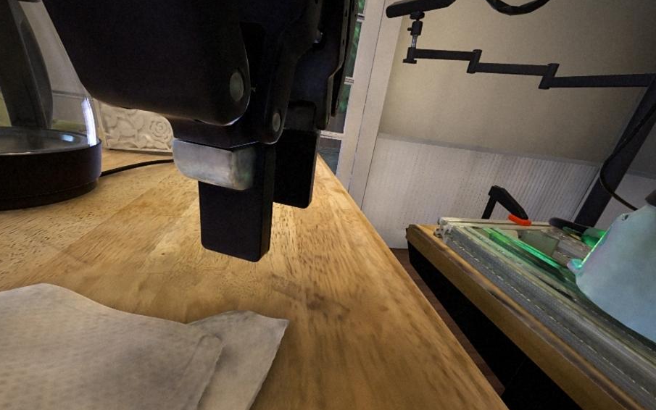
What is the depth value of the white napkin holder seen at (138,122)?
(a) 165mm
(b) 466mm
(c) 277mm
(b)

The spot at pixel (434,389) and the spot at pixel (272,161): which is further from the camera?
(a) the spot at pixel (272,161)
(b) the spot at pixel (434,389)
(b)

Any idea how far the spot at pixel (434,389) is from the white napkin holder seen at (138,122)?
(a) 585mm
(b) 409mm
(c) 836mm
(a)

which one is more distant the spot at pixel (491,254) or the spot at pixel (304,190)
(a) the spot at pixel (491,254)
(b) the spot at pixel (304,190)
(a)

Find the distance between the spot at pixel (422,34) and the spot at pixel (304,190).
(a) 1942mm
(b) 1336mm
(a)

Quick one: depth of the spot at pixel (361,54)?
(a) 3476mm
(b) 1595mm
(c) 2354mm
(b)

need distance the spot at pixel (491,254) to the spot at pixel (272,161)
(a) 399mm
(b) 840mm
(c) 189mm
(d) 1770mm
(a)

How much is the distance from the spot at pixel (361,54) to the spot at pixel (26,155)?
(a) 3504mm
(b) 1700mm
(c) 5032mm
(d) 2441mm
(b)

